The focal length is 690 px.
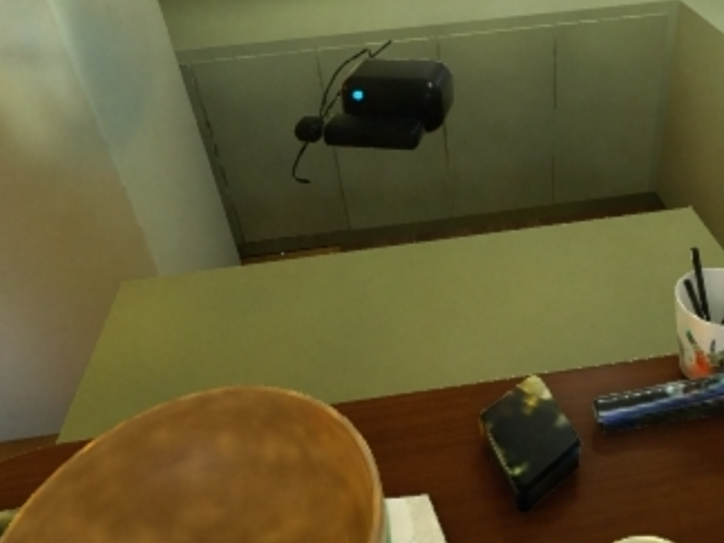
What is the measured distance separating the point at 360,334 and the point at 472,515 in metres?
0.471

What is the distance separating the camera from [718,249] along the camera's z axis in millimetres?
1109

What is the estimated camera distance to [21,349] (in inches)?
80.37

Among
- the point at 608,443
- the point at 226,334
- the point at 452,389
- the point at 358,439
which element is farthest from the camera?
the point at 226,334

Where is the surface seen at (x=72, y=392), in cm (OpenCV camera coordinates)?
(-80.6, 34.0, 214.9)

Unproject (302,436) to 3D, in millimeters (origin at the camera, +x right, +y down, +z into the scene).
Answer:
(-48, 146, 636)

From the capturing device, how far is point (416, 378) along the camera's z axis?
997 mm

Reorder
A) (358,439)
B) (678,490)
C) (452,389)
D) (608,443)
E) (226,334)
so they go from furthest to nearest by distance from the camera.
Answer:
(226,334), (452,389), (608,443), (678,490), (358,439)

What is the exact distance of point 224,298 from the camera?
1211mm

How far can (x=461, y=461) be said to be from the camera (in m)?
0.695

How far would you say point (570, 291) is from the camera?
1.086m

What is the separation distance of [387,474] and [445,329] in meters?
0.397

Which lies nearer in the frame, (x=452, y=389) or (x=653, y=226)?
(x=452, y=389)

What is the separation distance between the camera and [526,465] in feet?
2.068

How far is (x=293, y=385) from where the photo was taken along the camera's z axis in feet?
3.371

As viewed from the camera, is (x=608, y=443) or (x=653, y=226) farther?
(x=653, y=226)

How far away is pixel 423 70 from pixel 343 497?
1.135 metres

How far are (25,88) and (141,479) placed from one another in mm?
1207

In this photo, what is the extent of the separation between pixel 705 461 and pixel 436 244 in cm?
67.0

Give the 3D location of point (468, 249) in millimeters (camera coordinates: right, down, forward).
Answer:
(193, -40, 1215)

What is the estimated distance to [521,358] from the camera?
0.992 m

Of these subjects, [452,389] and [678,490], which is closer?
[678,490]

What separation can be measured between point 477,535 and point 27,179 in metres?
1.455
